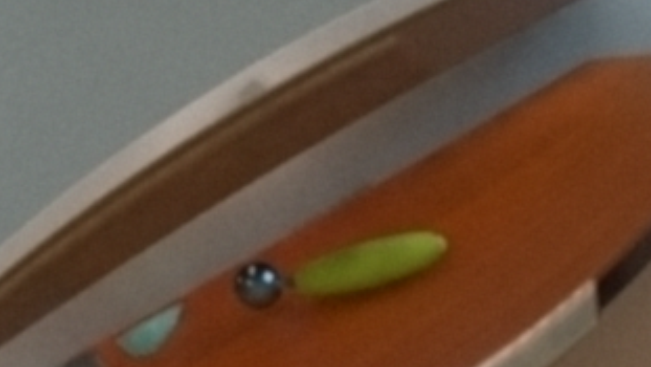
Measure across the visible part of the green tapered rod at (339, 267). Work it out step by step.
Real size ≈ 2.6 cm
Edges: (336, 251), (344, 291)
Size in the image = √((344 - 336)² + (291 - 251)²) = 41 px
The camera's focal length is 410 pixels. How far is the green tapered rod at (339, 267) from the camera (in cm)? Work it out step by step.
Distance = focal length × real size / size in the image = 410 × 2.6 / 41 = 26.0 cm
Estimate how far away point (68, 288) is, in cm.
16.7
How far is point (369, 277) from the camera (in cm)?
25.2
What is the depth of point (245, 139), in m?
0.163
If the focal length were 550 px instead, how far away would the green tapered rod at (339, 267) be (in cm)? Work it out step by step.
Distance = focal length × real size / size in the image = 550 × 2.6 / 41 = 34.9 cm
